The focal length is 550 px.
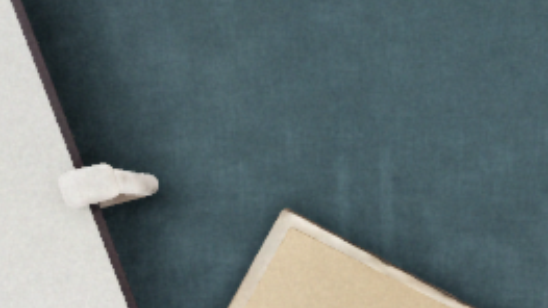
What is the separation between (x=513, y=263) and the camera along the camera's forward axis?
20.9 centimetres

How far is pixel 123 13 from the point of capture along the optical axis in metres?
0.23

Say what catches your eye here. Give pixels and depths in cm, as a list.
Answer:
- white stand [111, 188]: 18.7 cm

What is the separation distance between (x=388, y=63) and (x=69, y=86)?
12.4cm

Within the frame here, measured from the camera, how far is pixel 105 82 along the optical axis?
0.23 meters

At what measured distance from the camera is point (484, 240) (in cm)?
21.1

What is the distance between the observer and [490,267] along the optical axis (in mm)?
211

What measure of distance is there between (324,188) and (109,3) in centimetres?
10.7

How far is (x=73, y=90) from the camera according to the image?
0.24 meters

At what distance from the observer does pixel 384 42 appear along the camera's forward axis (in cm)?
21.7

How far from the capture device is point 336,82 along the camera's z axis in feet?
0.72

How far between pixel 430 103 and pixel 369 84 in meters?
0.03

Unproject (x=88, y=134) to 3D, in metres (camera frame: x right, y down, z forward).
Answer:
(-0.070, -0.006, 0.237)

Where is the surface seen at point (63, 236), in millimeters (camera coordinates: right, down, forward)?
(-65, 28, 188)
